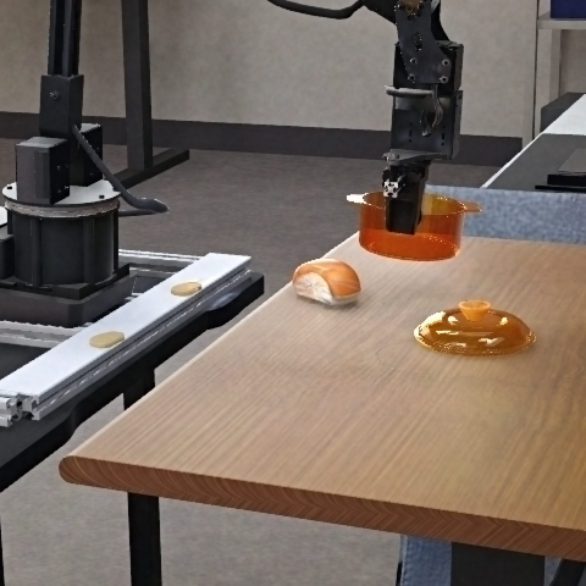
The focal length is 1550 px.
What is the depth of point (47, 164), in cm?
123.0
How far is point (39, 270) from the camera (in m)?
1.269
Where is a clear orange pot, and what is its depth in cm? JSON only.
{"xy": [435, 239], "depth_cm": 120.2}
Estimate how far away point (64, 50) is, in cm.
124.5
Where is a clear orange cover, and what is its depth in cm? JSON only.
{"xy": [464, 331], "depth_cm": 110.8}
